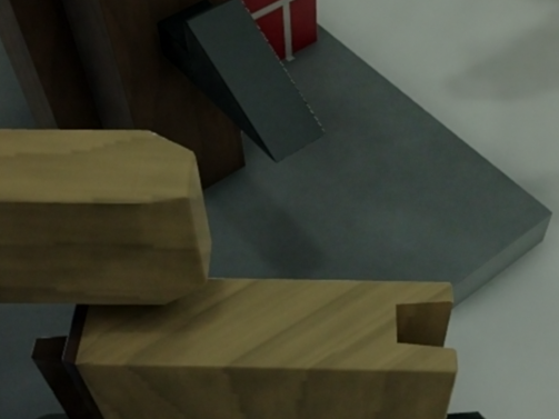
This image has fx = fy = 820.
range the point at (406,149) to the board at (332,377): 10.3 centimetres
closer to camera (the point at (510,191) vs the point at (293,302)): The point at (293,302)
sensor-to-point at (406,149) distance: 15.9 centimetres
measured depth of the board at (332,377): 6.1 centimetres
estimated depth of the point at (537,279): 15.1 centimetres
estimated depth of the point at (220,367): 6.1 centimetres
the point at (409,328) depth estimate: 6.6 centimetres
depth of the point at (555,233): 15.7 centimetres
